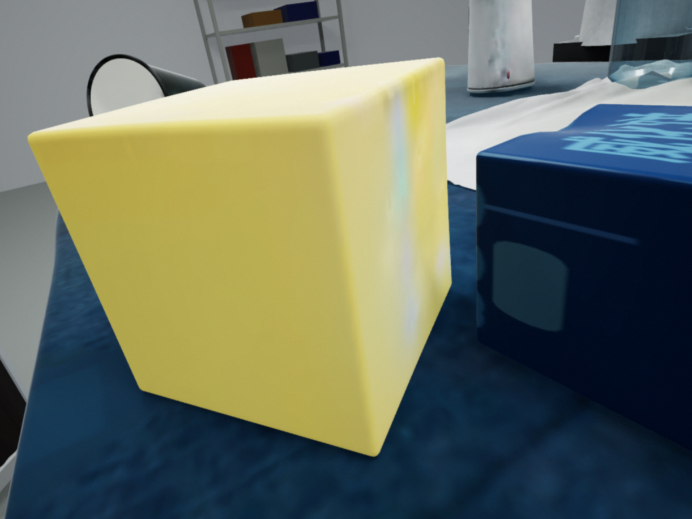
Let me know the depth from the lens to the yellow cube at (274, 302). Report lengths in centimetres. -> The distance from the camera to the yellow cube at (274, 302) comes out to 8.3 cm.
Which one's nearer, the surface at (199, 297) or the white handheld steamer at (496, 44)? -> When the surface at (199, 297) and the white handheld steamer at (496, 44) are compared by distance to the camera, the closer is the surface at (199, 297).
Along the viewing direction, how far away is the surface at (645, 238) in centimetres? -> In camera coordinates, the surface at (645, 238) has a depth of 7.5 cm.
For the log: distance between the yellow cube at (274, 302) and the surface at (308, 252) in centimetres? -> The actual distance between the yellow cube at (274, 302) and the surface at (308, 252) is close to 1.5 cm.
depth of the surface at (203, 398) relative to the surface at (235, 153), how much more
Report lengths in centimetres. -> The depth of the surface at (203, 398) exceeds that of the surface at (235, 153) by 3.9 cm.
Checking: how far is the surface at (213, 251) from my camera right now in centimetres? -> The distance between the lens and the surface at (213, 251) is 8.3 cm.
